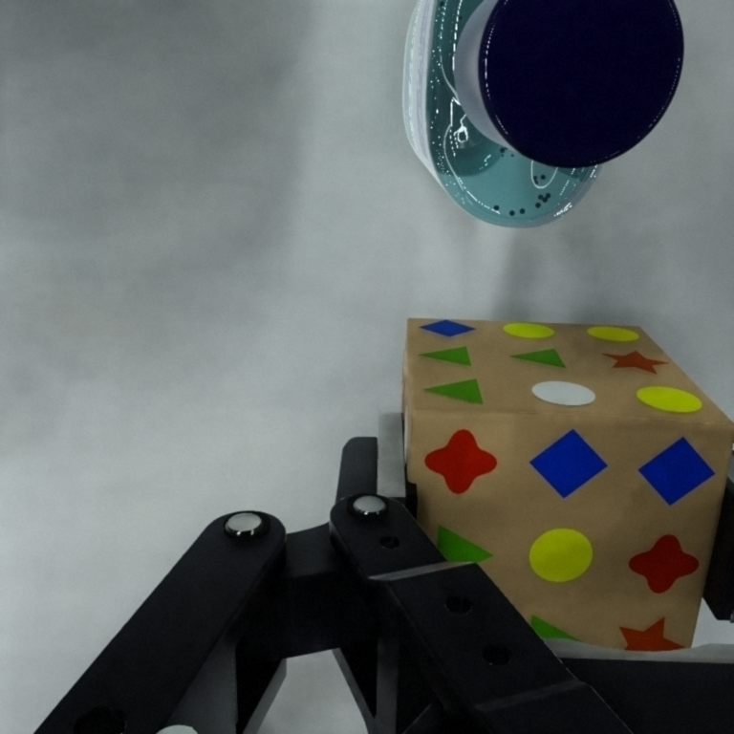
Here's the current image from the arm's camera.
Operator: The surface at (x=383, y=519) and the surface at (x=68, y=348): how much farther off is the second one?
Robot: 0.107 m
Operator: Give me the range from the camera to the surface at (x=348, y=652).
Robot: 0.118 m
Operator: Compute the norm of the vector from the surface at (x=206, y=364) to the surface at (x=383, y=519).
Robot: 0.122 m
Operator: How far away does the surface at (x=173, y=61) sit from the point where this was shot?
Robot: 0.197 m
